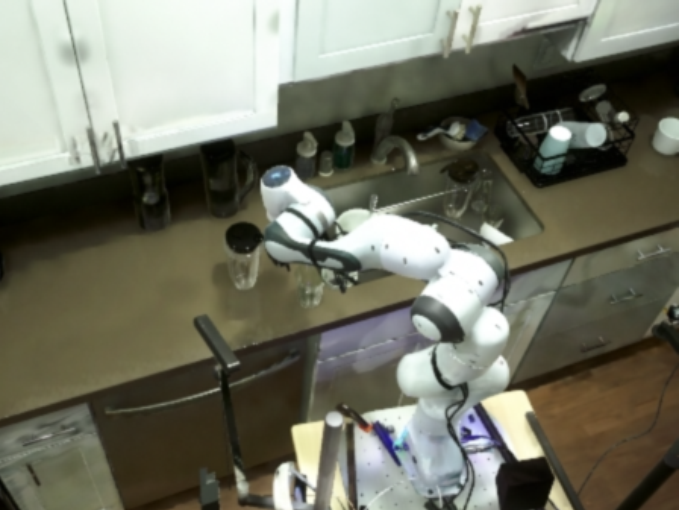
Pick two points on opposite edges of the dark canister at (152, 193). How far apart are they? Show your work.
Actual size ≈ 9.4 cm
Edge pixels: (133, 196), (166, 191)
Apparent size = sqrt((166 - 133)^2 + (196 - 191)^2) = 33 px
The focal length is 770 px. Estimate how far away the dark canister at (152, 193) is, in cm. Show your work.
Distance from the camera = focal length * actual size / apparent size = 770 * 9.4 / 33 = 219.3 cm
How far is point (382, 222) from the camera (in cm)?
152.7
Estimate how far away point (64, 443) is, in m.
2.106
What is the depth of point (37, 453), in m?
2.091
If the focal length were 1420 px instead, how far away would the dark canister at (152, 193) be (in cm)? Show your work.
Distance from the camera = focal length * actual size / apparent size = 1420 * 9.4 / 33 = 404.5 cm
